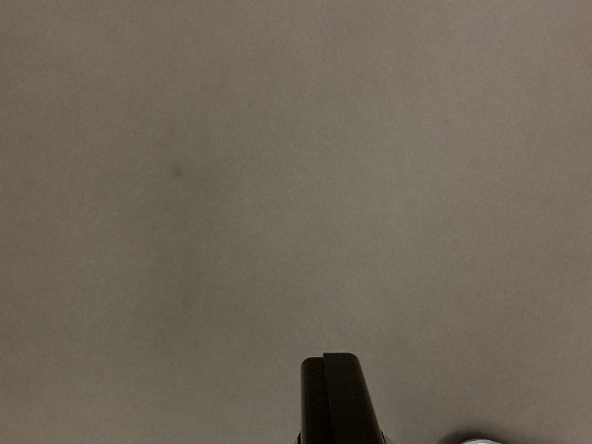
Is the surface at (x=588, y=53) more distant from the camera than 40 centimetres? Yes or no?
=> No.
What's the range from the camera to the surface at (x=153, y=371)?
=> ~27.4 centimetres.
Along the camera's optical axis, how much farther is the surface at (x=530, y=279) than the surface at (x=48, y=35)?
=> ~6.0 centimetres.
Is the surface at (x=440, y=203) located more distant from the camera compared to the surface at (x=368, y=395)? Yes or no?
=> Yes.
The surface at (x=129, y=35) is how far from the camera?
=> ~17.9 centimetres.
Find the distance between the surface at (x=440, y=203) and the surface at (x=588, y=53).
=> ~8.1 centimetres.
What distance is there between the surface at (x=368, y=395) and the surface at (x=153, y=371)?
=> ~23.3 centimetres.
